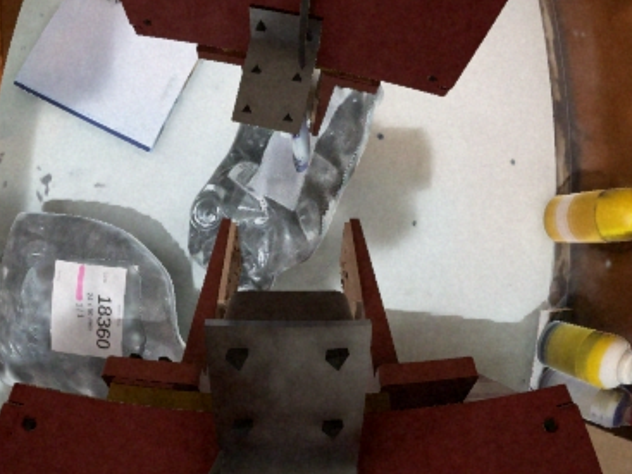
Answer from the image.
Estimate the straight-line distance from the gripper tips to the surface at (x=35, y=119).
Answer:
41.7 cm
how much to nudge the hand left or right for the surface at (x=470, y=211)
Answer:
23.7 cm to the right
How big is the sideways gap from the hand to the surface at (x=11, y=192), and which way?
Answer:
32.8 cm to the left
